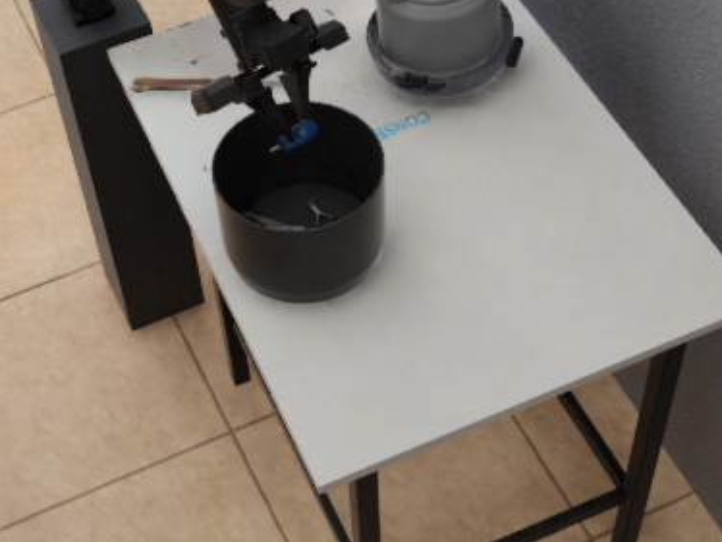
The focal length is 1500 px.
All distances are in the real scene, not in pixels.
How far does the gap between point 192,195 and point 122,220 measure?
20.18 inches

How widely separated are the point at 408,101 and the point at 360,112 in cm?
6.8

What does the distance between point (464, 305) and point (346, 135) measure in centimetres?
25.3

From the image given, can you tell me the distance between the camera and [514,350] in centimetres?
176.8

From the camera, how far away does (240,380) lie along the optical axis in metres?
2.565

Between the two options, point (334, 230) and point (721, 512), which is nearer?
point (334, 230)

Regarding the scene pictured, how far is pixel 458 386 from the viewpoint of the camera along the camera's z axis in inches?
68.50

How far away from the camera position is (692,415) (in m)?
2.335

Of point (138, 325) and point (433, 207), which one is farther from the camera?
point (138, 325)

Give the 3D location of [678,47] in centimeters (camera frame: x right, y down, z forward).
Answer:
(40.8, -28.8, 194.3)

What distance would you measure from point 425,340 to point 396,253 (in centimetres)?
13.5

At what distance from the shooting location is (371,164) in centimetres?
183.3

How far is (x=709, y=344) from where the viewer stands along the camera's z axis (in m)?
2.186

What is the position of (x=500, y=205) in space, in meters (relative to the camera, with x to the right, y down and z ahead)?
(0.177, -0.083, 1.902)

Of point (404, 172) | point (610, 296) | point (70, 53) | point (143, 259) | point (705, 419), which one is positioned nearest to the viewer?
point (610, 296)

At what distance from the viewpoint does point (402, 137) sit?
6.486 feet

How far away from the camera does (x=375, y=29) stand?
2.030 meters

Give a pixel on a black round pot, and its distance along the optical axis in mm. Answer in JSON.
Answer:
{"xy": [352, 184], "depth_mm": 1903}
